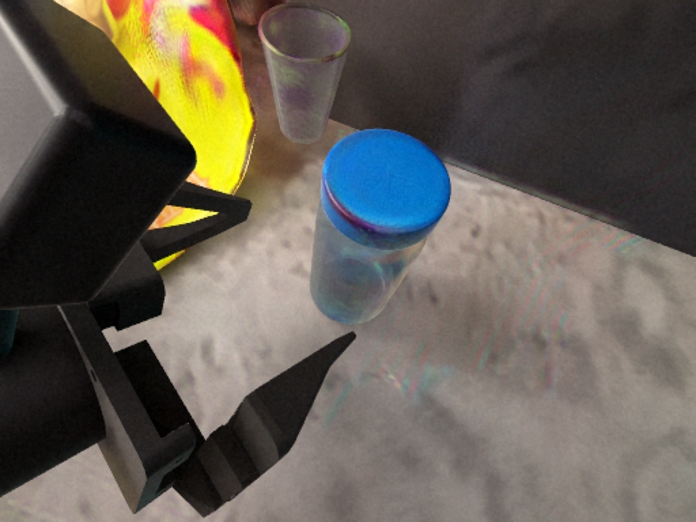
(1) depth check: the spot at (643, 91) vs the spot at (108, 218), which is farther
[A] the spot at (108, 218) [B] the spot at (643, 91)
Solution: B
(2) Who's closer to the camera, the clear container at pixel (297, 75) or the spot at (147, 374)?
[A] the spot at (147, 374) [B] the clear container at pixel (297, 75)
Solution: A
(3) Compute the depth of the spot at (359, 124) in camera coordinates.
[A] 350mm [B] 107mm [C] 59mm [D] 193mm
Solution: A
(4) I want to know how far the spot at (112, 29) is from the camera.
[A] 324mm [B] 1224mm [C] 630mm
Solution: A
(5) Of the two, the spot at (114, 235) and the spot at (412, 241), which one is farther back?
[A] the spot at (412, 241) [B] the spot at (114, 235)
Solution: A
(6) Quick check: how far is the clear container at pixel (297, 75) from the spot at (114, 235)?
[A] 235mm [B] 500mm
Solution: A
